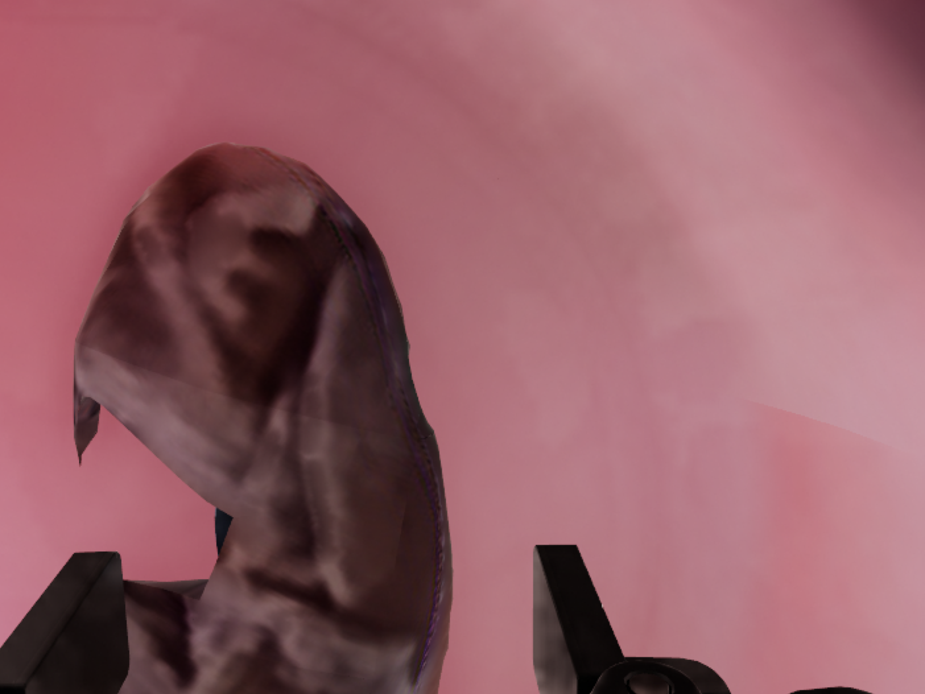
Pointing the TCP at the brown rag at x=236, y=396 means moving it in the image up.
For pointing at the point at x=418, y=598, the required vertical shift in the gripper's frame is down.
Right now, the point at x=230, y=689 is 3.9 cm from the gripper tips.
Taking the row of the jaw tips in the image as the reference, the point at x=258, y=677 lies below it.
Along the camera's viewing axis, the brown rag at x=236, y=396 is 16.2 cm out.
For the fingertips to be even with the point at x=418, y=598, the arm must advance 1.6 cm.
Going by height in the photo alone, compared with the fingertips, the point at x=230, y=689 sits lower.
